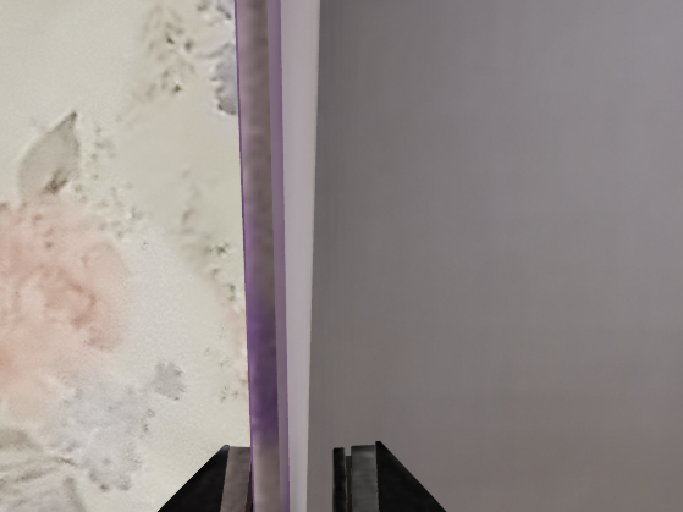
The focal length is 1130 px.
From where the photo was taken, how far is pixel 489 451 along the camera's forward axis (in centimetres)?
22.8

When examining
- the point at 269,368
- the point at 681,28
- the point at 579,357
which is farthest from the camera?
the point at 579,357

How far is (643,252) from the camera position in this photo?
0.214 m

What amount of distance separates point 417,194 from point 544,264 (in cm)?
2.8

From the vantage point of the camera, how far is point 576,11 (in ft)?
0.654

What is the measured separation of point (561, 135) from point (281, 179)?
0.120 metres

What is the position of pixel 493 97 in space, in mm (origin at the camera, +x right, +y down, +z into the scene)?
(27, -29, 205)

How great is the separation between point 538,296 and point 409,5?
0.199 ft

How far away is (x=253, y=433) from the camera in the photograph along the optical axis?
3.67 inches

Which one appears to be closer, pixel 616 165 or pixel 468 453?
pixel 616 165

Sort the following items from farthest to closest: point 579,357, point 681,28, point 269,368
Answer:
point 579,357 → point 681,28 → point 269,368

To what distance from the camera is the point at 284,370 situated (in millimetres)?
101

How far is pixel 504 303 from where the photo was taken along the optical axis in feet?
0.714

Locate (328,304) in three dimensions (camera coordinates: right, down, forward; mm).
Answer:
(-3, 9, 218)

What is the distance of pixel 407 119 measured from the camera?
20.6 cm

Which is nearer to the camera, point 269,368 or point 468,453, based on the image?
point 269,368

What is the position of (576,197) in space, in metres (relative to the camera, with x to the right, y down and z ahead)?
(0.044, -0.011, 0.210)

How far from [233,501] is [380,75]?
103mm

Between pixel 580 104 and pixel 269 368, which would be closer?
pixel 269 368

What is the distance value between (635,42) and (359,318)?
7.2cm

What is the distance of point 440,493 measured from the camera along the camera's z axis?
9.12 inches

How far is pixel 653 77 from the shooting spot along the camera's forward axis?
7.99 inches

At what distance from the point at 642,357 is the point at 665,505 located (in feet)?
0.112
